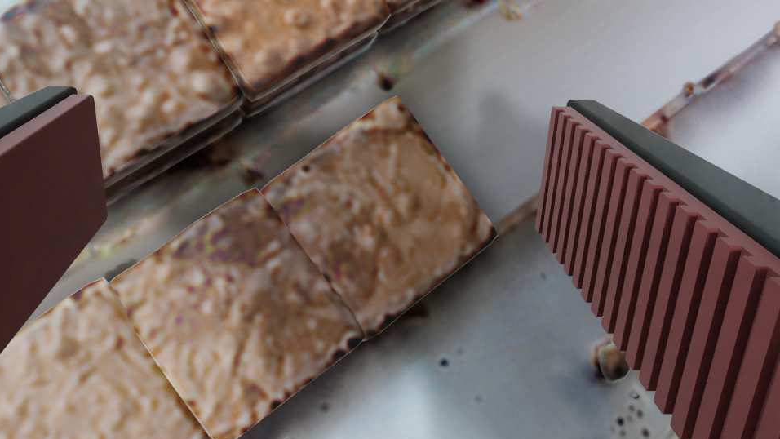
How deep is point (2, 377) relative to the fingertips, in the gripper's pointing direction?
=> 4.4 centimetres
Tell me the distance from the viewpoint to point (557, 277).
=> 25.7 centimetres
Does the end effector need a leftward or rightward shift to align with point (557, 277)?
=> right
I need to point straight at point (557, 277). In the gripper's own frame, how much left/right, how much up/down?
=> 8.2 centimetres to the right, 8.0 centimetres down
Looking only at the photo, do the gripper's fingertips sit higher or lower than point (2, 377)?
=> higher
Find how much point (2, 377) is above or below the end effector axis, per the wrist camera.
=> 7.5 centimetres down
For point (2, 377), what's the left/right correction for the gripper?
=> 8.9 centimetres to the left
